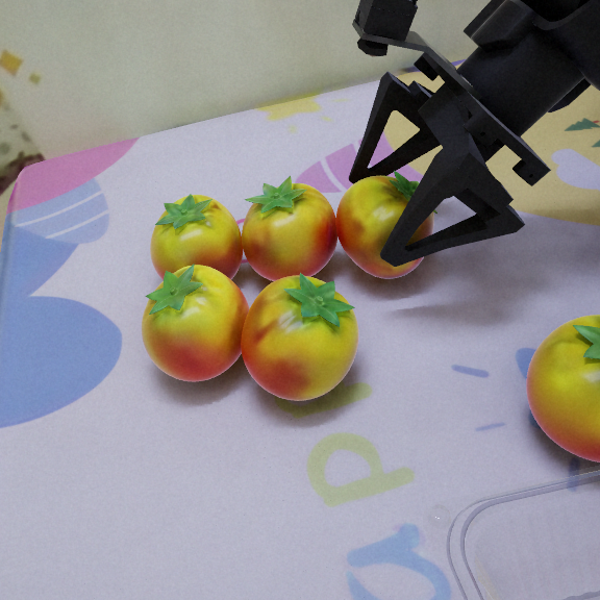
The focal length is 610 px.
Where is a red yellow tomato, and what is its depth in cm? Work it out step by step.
Position in the image: (315, 353)
Edges: (285, 398), (315, 278)
Apparent size = √((315 − 285)² + (398 − 278)²) = 124 px
Actual size ≈ 7.3 cm
Distance = focal length × actual size ÷ apparent size = 610 × 7.3 ÷ 124 = 35.9 cm
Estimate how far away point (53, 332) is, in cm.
45.5
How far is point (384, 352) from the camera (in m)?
0.391
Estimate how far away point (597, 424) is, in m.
0.284
